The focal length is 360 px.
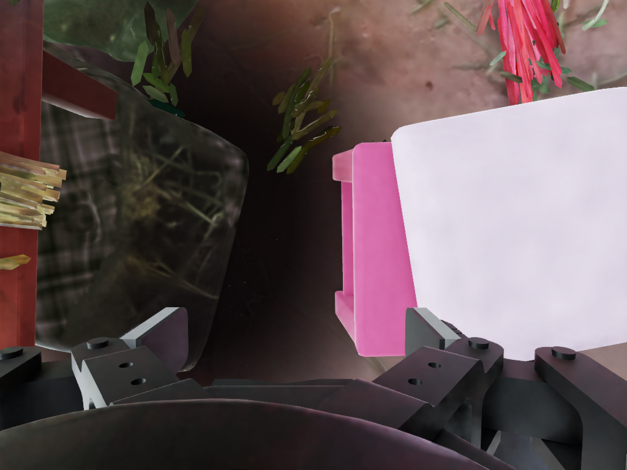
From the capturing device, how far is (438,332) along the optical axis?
0.352 feet

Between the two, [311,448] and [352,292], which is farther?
[352,292]

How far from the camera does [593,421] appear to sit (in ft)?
0.221

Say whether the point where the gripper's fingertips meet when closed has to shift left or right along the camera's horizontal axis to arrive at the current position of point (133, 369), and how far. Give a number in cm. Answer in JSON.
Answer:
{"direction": "left", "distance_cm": 2.8}

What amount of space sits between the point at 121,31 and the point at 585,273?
0.635 metres

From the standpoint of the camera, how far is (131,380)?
65 mm

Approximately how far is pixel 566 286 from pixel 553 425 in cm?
30.4

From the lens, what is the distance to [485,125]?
32.1cm

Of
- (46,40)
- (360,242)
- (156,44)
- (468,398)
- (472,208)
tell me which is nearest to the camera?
(468,398)

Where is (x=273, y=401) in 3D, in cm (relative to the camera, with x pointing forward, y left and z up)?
(6.9, 0.8, -3.2)

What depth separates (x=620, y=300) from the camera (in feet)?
1.095

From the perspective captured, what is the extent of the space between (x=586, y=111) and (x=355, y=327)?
0.983 feet

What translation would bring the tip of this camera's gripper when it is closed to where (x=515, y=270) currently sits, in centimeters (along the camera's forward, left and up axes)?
(18.3, -19.3, 0.5)

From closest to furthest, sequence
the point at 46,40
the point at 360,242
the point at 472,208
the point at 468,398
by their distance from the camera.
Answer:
the point at 468,398 < the point at 472,208 < the point at 360,242 < the point at 46,40

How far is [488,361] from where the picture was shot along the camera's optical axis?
0.277 ft

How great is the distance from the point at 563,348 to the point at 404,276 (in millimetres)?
282

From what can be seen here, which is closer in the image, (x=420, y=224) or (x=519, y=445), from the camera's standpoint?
(x=420, y=224)

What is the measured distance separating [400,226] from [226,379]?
1.006ft

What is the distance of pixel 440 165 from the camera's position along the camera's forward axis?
32.0cm

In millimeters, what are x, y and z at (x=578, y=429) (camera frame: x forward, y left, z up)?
(83, -62, -46)

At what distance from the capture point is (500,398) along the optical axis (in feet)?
0.290

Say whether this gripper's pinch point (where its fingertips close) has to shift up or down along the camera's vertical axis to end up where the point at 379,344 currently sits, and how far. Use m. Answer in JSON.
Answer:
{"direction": "down", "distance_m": 0.077}

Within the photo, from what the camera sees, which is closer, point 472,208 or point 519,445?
point 472,208

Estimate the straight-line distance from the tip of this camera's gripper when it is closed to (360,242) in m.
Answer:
0.229

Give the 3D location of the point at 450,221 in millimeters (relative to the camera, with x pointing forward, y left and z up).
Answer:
(324, -125, 12)

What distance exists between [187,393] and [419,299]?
31.7 cm

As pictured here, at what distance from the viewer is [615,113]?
0.321m
